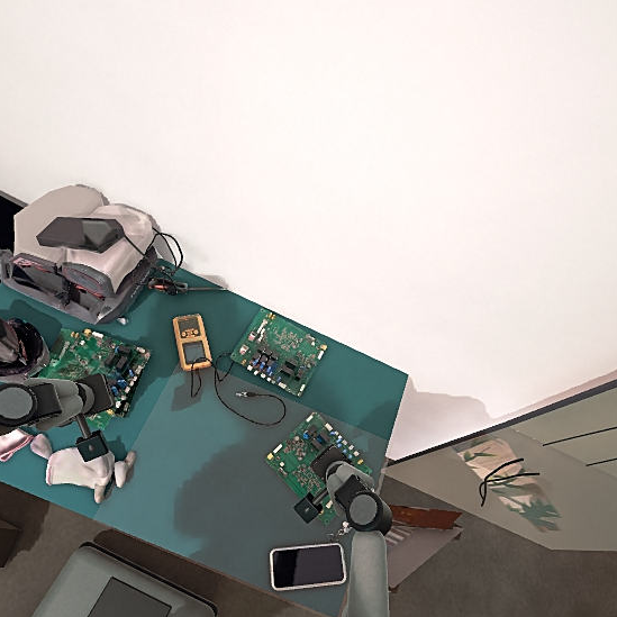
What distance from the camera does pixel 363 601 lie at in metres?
0.618

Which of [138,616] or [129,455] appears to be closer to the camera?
[129,455]

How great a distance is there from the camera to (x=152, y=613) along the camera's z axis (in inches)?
50.10

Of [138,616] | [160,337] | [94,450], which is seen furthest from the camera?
[138,616]

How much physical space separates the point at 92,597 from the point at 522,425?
1280 millimetres

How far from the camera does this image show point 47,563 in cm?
142.7

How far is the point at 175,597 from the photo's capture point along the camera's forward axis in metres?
1.316

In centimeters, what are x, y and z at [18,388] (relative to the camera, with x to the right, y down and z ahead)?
(-41.0, 11.4, 63.8)

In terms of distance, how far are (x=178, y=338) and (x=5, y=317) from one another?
38.3cm

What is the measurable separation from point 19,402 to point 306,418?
2.043ft

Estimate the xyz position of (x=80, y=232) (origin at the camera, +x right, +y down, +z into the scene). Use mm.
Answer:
(-475, -158, 946)

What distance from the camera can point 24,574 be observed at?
1.400 meters

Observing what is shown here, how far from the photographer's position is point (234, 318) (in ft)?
3.841

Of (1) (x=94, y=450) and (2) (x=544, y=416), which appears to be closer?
(1) (x=94, y=450)

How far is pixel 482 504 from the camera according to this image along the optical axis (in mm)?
1663

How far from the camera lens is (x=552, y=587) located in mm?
1773

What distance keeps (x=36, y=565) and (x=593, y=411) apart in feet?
5.471
